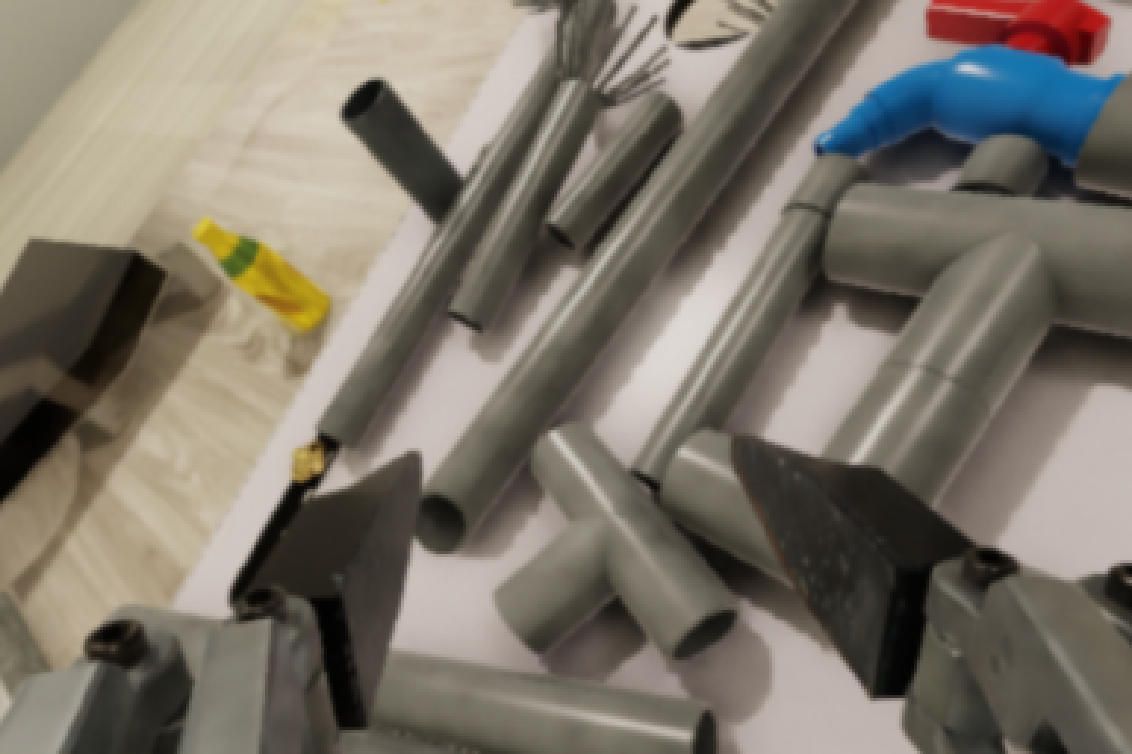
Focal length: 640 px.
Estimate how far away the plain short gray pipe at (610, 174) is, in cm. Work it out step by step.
Physical size ≈ 8.0 cm
Edges: (556, 241), (672, 99)
Size in pixels = √((672 − 556)² + (241 − 99)²) = 183 px
Depth = focal length × physical size ÷ size in pixels = 640 × 8.0 ÷ 183 = 28.0 cm
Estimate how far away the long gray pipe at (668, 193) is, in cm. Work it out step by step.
Physical size ≈ 2.6 cm
Edges: (648, 179), (701, 217)
Size in pixels = √((701 − 648)² + (217 − 179)²) = 65 px
Depth = focal length × physical size ÷ size in pixels = 640 × 2.6 ÷ 65 = 25.6 cm
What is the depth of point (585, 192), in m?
0.286
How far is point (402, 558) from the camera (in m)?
0.109
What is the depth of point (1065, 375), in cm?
18.4
